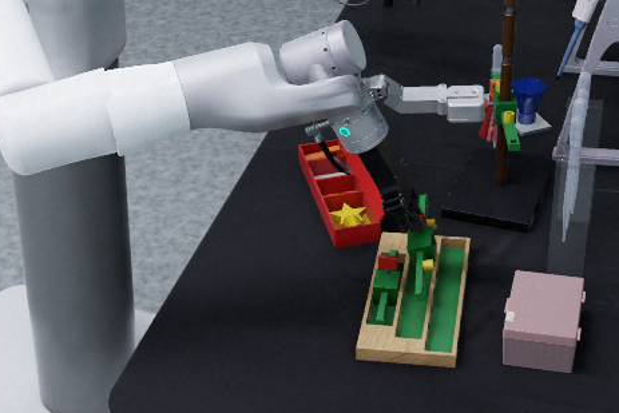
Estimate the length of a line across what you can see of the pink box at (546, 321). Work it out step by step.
Real size ~ 8.3 cm
Endpoints: (505, 316), (578, 325)
Apparent size = sqrt((578 - 505)**2 + (325 - 316)**2) = 74 px
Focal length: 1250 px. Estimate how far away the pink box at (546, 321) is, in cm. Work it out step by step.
Depth = focal length * real size / apparent size = 1250 * 8.3 / 74 = 140.2 cm
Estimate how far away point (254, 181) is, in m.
1.80
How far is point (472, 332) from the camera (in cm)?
150.8
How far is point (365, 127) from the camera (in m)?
1.41
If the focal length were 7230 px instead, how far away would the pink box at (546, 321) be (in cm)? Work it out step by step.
Depth = focal length * real size / apparent size = 7230 * 8.3 / 74 = 810.9 cm
